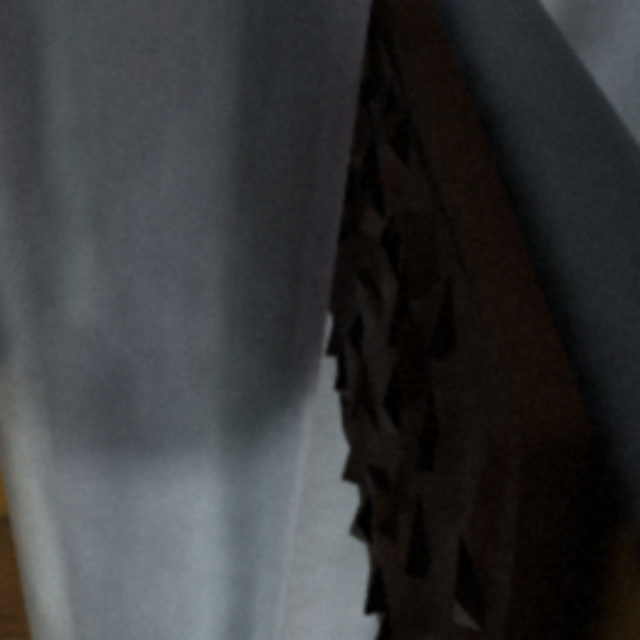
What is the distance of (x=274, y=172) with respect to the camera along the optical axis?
2.62 inches

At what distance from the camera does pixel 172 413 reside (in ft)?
0.26

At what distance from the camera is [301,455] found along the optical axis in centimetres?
9.5

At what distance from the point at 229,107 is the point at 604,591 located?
2.7 cm

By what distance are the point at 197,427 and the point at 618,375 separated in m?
0.04

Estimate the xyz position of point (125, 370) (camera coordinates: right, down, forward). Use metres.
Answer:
(-0.010, 0.002, 0.076)

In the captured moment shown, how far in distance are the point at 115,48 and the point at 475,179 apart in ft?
0.05

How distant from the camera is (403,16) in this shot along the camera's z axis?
0.07 meters

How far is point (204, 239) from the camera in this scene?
68 mm

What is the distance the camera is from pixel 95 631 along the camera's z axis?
10.2 centimetres

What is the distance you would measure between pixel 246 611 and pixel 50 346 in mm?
35

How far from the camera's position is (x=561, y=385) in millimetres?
45

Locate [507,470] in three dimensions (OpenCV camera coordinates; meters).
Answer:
(0.005, 0.004, 0.045)

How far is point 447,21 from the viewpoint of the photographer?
0.07 metres

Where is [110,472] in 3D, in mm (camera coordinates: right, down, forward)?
(-11, 8, 84)

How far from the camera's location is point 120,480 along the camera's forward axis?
85 millimetres
